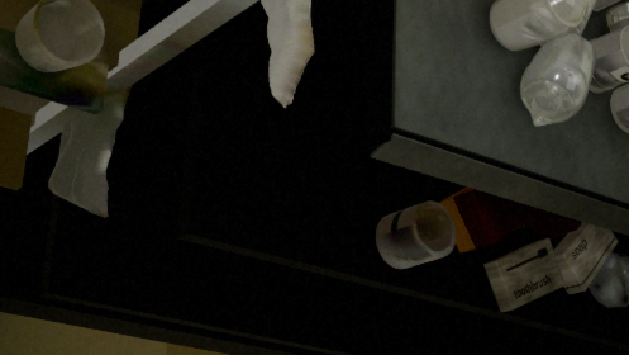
- Can you tell how far the small white pot near 61,33 is from the camera? A rough figure will do.
- approximately 140 centimeters
- From the camera's point of view, which is nearer: the clear tub near 571,65 or point 529,251?
- the clear tub near 571,65
- How far is the white box near 519,269 from me, looking through this camera? A rough figure will do.
- approximately 181 centimeters
- distance from camera to point 58,0? A rough figure will do.
- approximately 135 centimeters
